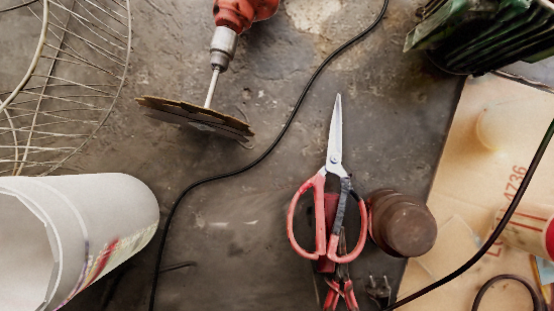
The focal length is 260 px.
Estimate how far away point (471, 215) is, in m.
0.381
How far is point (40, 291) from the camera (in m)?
0.261
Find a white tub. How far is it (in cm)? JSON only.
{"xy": [18, 254], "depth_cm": 27.6}
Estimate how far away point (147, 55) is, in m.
0.361
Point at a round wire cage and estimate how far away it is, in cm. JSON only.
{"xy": [44, 24], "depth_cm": 23.7}
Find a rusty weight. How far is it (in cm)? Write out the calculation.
Position in the image: (404, 229)
Edges: (399, 191), (403, 258)
Span in the image = sqrt((403 - 399)^2 + (258 - 191)^2) = 67 px
Actual span ≈ 8.5 cm
Depth = focal length * actual span / span in the image = 260 * 8.5 / 67 = 33.0 cm
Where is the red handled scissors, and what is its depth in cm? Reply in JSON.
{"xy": [321, 234], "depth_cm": 32.5}
